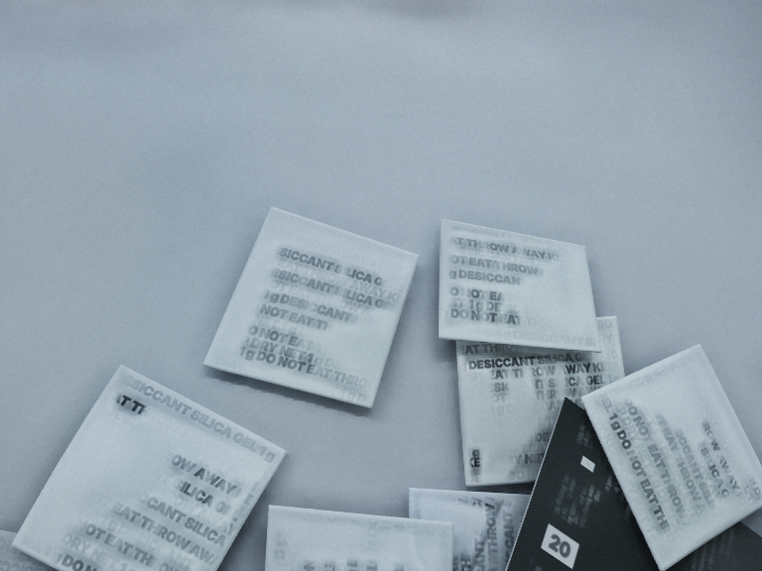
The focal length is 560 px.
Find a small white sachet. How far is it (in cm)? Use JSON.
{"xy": [136, 456], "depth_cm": 11.7}
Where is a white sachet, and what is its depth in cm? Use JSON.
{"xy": [332, 308], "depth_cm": 13.1}
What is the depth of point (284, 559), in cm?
11.4
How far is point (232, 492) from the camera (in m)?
0.119
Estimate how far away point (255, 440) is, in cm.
12.5
